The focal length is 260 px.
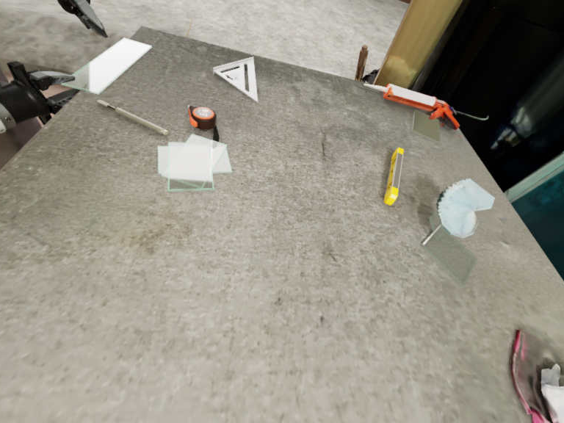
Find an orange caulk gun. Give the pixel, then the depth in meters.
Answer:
[420, 103], 1.006 meters

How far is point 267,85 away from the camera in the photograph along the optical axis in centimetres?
89.8

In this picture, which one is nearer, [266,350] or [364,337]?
[266,350]

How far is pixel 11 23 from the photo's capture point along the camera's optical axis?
6.141 feet

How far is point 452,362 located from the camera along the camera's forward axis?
0.440 m

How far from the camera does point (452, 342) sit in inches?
18.17

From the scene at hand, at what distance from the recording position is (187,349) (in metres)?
0.387

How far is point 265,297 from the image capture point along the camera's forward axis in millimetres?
453

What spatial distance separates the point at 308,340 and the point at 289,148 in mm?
481

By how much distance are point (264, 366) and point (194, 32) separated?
9.175 feet

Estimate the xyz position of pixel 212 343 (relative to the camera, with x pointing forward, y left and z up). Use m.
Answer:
(0.398, 0.100, -0.196)

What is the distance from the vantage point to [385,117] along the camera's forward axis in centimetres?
93.7

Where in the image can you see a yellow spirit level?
(393, 186)

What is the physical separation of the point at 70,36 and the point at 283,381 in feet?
8.441

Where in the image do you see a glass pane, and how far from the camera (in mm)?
(120, 53), 819 mm

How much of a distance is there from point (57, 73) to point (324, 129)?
0.680 metres

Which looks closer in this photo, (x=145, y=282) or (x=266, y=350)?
(x=266, y=350)

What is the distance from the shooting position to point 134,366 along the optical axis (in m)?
0.366

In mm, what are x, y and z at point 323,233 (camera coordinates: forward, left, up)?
(559, -94, -48)

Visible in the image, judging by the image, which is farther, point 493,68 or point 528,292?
point 493,68
